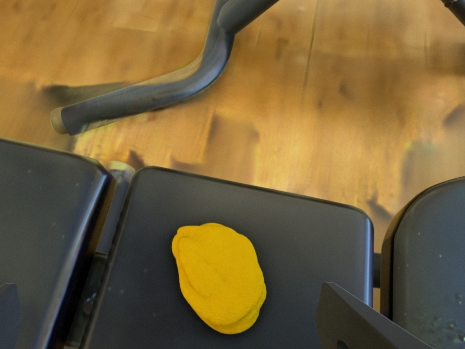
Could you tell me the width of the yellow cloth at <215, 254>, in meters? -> about 0.06 meters
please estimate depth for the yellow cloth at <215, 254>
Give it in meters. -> about 0.30 meters
